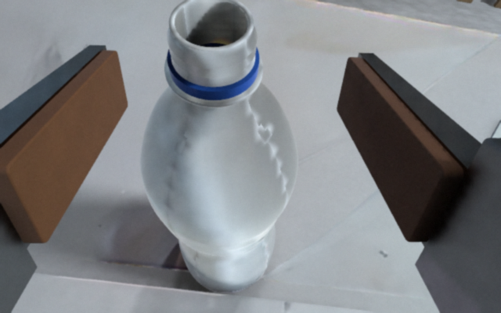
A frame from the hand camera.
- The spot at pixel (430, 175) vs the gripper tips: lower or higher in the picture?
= lower
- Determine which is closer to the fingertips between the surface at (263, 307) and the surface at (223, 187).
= surface at (223, 187)
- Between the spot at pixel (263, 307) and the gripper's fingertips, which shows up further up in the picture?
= the gripper's fingertips
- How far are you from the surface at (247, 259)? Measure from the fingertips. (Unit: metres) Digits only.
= 0.174
